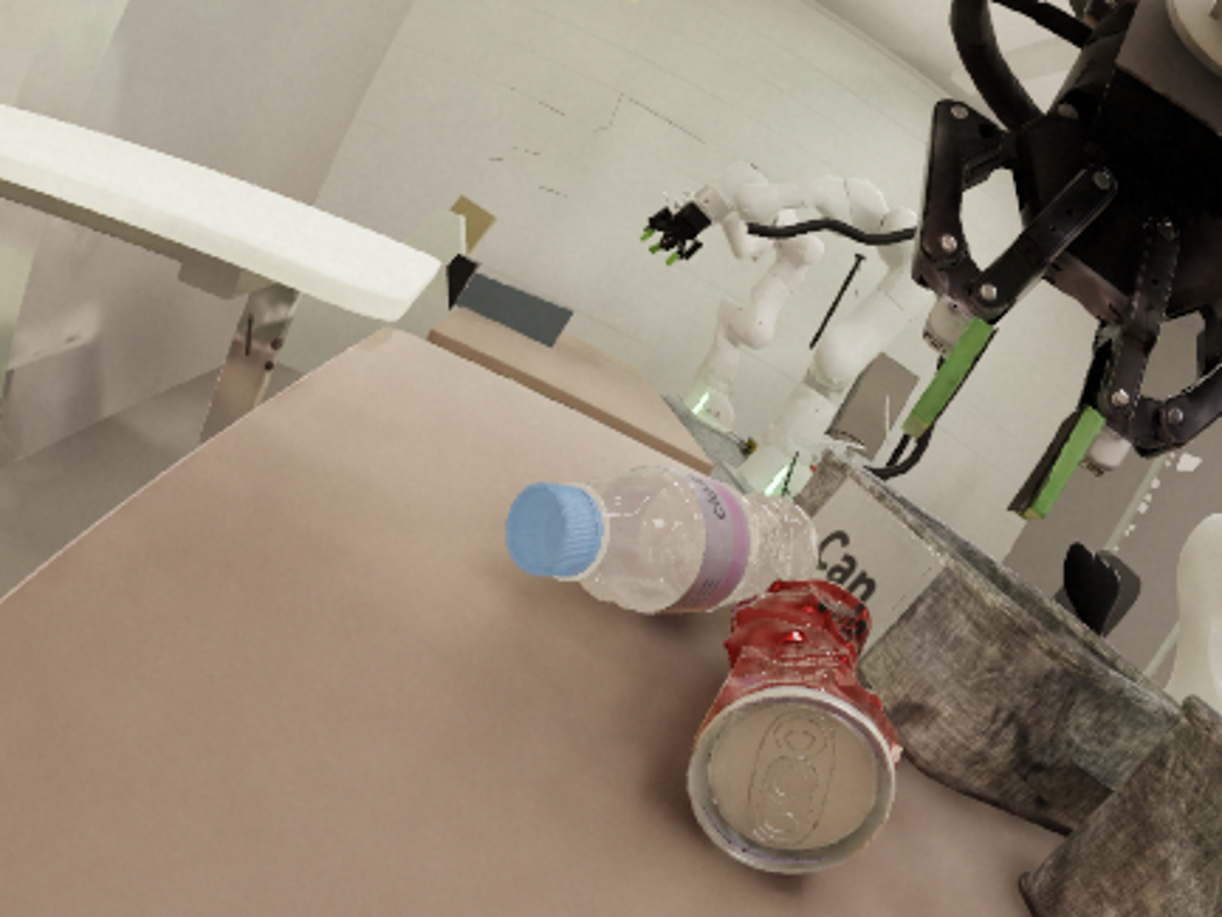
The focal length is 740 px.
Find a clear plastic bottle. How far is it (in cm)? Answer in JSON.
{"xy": [647, 526], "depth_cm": 24.9}
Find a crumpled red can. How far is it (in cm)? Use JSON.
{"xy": [791, 774], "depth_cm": 16.2}
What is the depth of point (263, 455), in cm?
24.6
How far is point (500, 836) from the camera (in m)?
0.143
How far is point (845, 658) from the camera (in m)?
0.211
